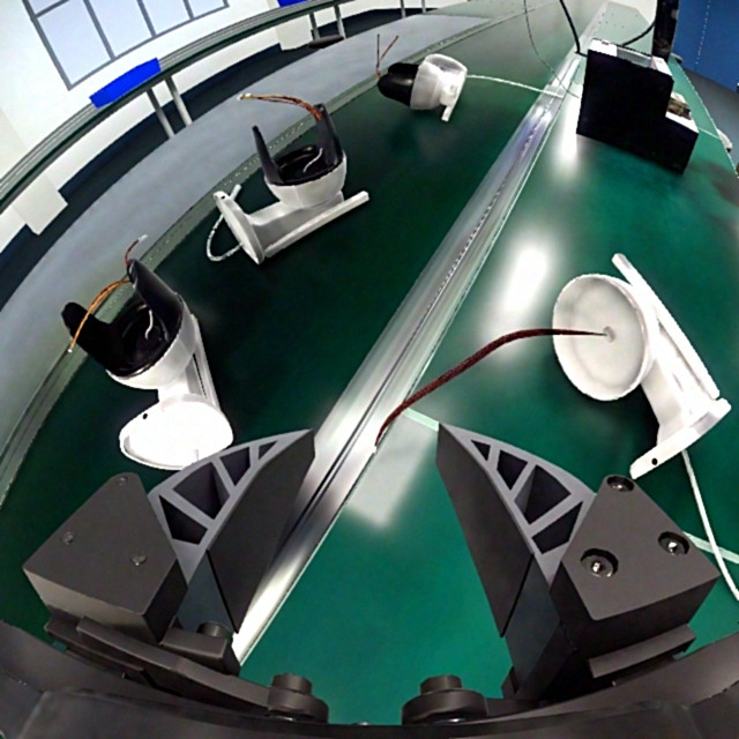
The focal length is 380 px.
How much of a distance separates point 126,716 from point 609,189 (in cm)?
54.4

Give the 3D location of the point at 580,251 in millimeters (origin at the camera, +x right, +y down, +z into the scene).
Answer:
(215, -121, 331)

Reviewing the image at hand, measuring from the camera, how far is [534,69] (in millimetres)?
633

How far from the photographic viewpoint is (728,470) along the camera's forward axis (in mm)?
203

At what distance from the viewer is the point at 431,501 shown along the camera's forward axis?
0.797 ft

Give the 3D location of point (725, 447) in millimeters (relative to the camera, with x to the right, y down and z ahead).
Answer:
(299, 66, 212)

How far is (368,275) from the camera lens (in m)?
0.356

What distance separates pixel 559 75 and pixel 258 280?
2.720ft

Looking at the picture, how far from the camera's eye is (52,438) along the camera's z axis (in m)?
0.324

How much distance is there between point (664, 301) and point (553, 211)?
0.158 metres

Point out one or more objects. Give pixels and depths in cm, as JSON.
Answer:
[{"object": "white holder", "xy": [613, 336], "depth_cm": 23.9}, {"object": "screw feeder machine", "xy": [622, 79], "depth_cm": 32.6}]

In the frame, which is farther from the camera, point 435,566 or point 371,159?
point 371,159

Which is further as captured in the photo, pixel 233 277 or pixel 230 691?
pixel 233 277

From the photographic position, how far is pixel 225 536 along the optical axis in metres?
0.063

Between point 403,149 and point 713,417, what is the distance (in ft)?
1.599

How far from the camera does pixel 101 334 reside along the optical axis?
259mm

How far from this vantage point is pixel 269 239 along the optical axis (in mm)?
380
